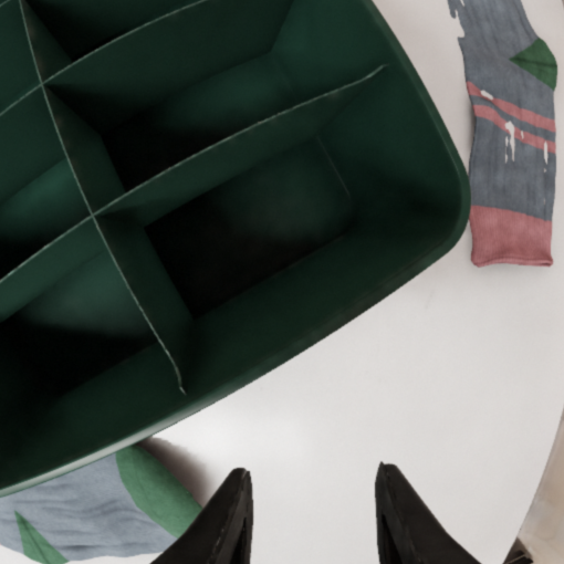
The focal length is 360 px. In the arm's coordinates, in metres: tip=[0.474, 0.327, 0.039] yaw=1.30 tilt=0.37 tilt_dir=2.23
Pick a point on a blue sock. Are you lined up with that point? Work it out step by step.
Blue sock: at (515, 56)
Going straight down, the gripper lands at: (271, 370)
Gap right in the picture ≈ 0.187 m
Gap up in the picture ≈ 0.215 m
Picture right, in the arm's axes = (cos(yaw), sin(yaw)) = (cos(1.30), sin(1.30)) = (0.267, 0.964)
Picture up, in the arm's axes = (-sin(yaw), cos(yaw)) = (-0.964, 0.267)
Move = gap right × picture right + gap up × picture up = 0.187 × (0.267, 0.964) + 0.215 × (-0.964, 0.267) = (-0.157, 0.238) m
Goal = tip + move = (0.474, 0.327) + (-0.157, 0.238) = (0.317, 0.565) m
Distance to move = √((-0.157)² + 0.238²) = 0.285 m
Lined up (within 0.02 m)? 0.285 ≥ 0.02, so no
